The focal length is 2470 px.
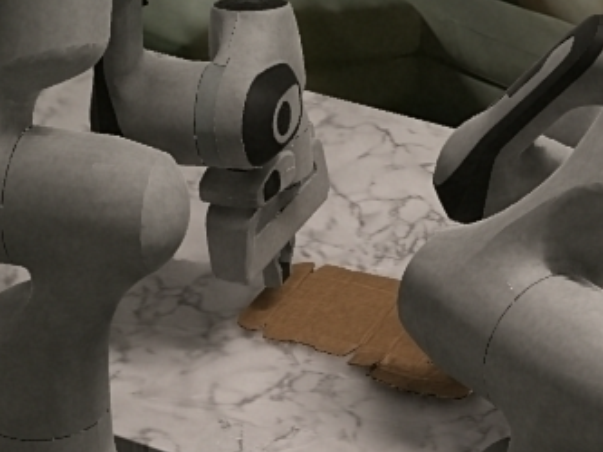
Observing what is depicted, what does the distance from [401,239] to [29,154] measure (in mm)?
735

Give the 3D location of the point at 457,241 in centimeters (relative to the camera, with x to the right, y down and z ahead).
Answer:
(11.1, 1.1, 176.0)

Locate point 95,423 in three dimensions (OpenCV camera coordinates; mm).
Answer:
(-167, 160, 2001)

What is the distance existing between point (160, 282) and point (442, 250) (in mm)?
756

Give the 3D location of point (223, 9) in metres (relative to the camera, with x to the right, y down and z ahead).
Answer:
(-0.071, -0.197, 2.264)

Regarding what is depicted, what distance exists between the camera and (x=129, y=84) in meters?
2.222

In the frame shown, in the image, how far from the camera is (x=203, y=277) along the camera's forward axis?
8.157ft

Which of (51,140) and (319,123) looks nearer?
(51,140)

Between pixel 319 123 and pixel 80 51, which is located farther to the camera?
pixel 319 123

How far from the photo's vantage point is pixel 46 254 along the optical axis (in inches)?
74.37

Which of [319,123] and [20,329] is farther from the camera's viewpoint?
[319,123]

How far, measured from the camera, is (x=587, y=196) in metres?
1.699

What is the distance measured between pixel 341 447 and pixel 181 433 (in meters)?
0.146

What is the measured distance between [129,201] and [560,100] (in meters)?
0.385

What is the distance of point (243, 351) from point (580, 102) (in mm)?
501

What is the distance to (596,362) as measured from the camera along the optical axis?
1.640 m

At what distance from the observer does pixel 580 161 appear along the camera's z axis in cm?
171.4

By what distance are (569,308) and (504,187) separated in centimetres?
43.2

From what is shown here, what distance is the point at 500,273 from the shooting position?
171.8 centimetres

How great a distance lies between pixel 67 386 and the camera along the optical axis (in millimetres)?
1962

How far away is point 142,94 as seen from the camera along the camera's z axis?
7.289ft
